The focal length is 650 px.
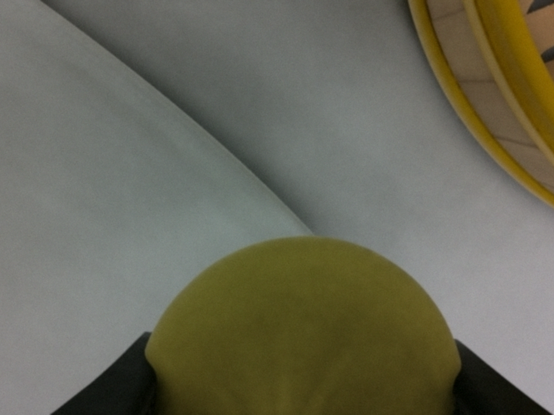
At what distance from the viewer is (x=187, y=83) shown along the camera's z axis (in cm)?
19.9

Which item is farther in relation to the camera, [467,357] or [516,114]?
[516,114]

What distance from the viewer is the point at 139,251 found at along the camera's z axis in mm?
201

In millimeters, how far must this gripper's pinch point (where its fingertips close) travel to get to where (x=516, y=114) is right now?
77

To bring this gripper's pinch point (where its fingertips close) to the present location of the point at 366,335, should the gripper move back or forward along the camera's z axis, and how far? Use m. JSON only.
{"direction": "back", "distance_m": 0.028}

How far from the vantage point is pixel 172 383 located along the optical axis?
97mm

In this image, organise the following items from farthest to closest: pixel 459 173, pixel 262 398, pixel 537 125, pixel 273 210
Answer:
pixel 459 173
pixel 273 210
pixel 537 125
pixel 262 398

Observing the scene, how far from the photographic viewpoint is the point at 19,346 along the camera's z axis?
0.683ft

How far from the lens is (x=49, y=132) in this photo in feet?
0.637

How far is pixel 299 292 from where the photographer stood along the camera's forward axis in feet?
0.310

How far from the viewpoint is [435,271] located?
0.210 metres

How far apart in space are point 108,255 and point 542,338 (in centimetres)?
14.1

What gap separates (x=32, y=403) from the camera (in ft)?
0.696

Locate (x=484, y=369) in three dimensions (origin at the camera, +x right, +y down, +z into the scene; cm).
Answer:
(3.2, 2.5, 10.3)

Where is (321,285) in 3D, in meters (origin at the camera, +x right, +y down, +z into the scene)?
(0.006, 0.011, 0.095)

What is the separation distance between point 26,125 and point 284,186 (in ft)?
0.264

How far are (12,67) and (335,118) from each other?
9.7cm

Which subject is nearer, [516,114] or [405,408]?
[405,408]

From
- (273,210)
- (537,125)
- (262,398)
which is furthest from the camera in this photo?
(273,210)

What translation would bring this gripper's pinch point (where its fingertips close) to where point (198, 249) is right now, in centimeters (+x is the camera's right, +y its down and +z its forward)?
(-2.8, -1.9, 7.9)

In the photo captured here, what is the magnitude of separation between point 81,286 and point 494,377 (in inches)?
5.52

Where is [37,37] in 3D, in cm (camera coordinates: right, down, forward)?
(-6.7, -4.8, 18.1)

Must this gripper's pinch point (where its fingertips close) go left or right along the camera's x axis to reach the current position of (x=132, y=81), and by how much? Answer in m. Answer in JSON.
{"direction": "left", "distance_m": 0.043}

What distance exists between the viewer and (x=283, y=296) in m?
0.095

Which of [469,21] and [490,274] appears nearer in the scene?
[469,21]

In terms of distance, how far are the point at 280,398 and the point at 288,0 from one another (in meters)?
0.136
